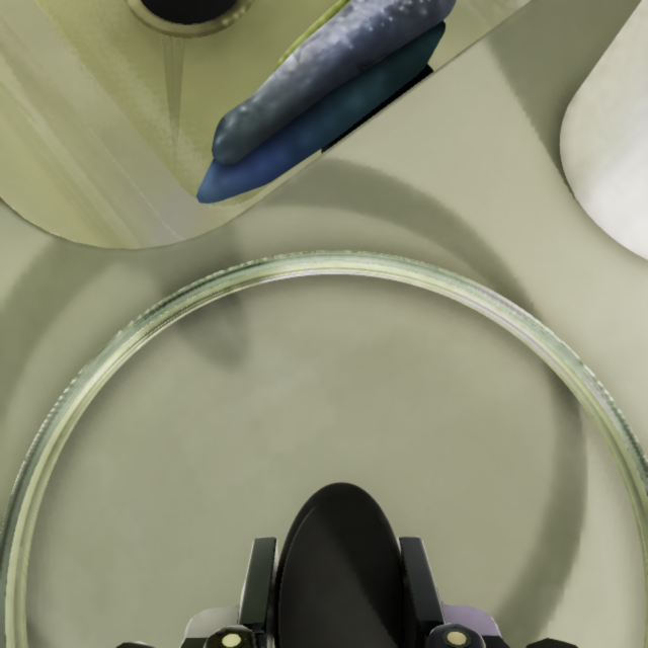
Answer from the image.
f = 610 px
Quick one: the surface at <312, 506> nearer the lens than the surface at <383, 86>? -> yes
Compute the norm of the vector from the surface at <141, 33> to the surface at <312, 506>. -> approx 44.7 centimetres
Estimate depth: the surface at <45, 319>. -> 24.5 centimetres from the camera.
